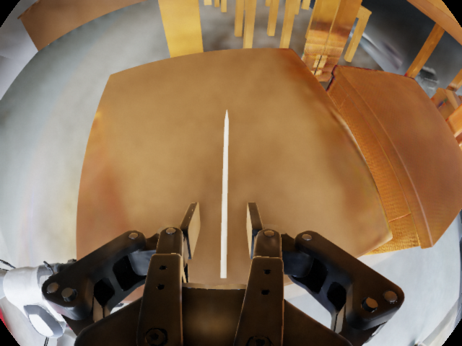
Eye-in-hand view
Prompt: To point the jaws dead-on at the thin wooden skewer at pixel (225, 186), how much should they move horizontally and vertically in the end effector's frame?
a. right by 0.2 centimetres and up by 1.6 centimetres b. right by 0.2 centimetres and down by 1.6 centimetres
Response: a

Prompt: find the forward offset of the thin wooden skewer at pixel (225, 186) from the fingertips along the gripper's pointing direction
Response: 1.6 centimetres

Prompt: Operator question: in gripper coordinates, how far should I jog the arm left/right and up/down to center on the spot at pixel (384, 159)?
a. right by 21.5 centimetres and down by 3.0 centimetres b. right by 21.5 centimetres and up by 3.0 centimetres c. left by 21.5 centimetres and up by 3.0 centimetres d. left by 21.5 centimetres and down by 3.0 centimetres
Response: b

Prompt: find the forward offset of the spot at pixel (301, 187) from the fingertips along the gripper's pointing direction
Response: 1.9 centimetres

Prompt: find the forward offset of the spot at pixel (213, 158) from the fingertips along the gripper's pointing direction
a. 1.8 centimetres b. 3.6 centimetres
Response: b

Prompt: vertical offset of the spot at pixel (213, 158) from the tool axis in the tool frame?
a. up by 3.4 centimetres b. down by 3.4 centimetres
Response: a

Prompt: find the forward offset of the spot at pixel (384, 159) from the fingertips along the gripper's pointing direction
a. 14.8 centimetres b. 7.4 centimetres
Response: b

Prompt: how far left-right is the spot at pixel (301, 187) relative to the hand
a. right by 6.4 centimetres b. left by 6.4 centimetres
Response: a

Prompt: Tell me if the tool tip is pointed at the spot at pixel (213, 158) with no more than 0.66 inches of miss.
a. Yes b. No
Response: b

